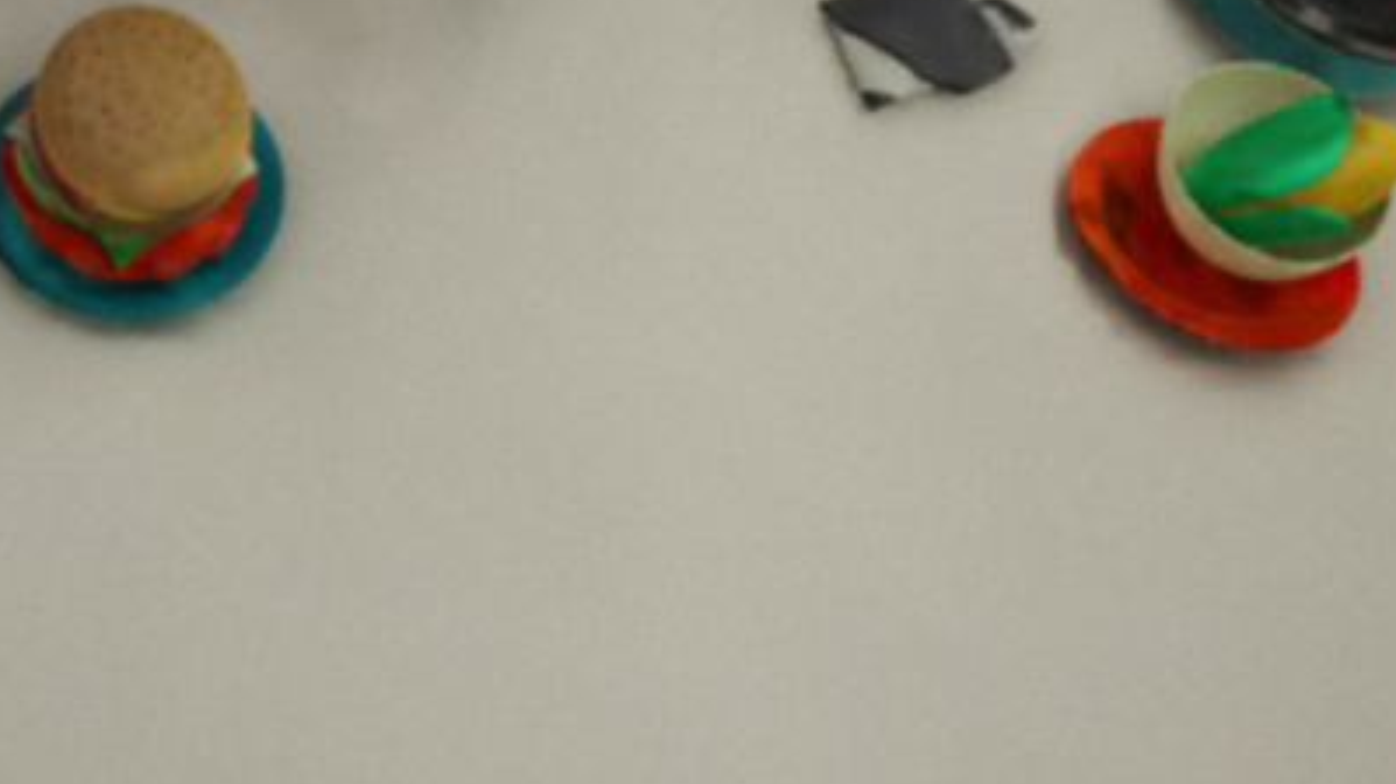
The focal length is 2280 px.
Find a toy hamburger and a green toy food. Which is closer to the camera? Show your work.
Toy hamburger: at (148, 96), depth: about 67.2 cm
Green toy food: at (1320, 152), depth: about 76.0 cm
Comparison: 67.2 < 76.0
Closer: toy hamburger
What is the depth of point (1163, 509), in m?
0.739
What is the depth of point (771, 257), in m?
0.768
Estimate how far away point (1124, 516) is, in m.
0.735
